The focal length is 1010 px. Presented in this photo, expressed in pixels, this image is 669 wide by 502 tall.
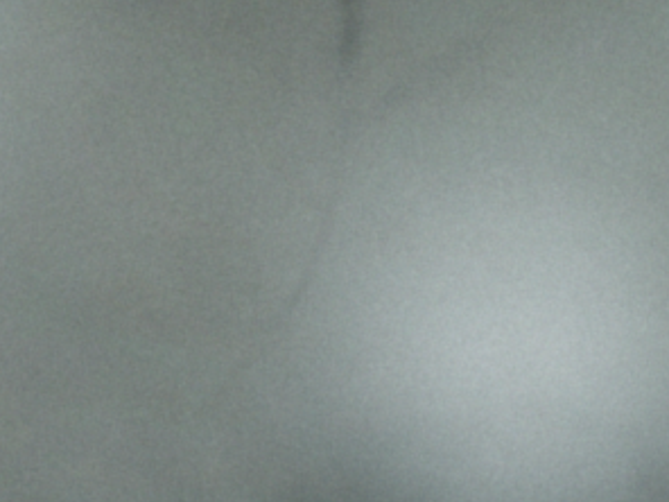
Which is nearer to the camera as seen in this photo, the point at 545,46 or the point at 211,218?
the point at 545,46

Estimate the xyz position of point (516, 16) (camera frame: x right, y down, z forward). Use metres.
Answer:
(0.038, -0.049, 0.210)

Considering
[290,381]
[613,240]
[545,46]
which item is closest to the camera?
[545,46]

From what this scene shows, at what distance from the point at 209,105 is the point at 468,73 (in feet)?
0.187

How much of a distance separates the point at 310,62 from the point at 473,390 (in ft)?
0.309

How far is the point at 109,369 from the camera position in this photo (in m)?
0.256

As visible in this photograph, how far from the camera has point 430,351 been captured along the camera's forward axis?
25.0cm

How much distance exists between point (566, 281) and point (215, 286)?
0.276ft

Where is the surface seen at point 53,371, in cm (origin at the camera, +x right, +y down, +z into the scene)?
(-7.1, 3.1, 25.7)

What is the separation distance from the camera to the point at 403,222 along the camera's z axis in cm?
23.4

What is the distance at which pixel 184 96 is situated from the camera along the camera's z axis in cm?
22.1

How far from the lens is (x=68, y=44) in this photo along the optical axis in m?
0.217

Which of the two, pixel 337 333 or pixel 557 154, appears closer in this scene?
pixel 557 154

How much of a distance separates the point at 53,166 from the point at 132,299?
0.123 feet

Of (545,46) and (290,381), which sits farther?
(290,381)

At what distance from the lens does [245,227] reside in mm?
236

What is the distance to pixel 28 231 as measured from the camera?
23.9 cm

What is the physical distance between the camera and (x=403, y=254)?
0.779 feet

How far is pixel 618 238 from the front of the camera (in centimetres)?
23.3

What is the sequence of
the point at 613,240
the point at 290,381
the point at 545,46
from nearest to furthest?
the point at 545,46, the point at 613,240, the point at 290,381

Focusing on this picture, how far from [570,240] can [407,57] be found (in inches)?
2.31

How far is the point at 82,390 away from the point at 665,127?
156 mm

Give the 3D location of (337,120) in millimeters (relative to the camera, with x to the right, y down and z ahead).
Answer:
(1, -29, 223)
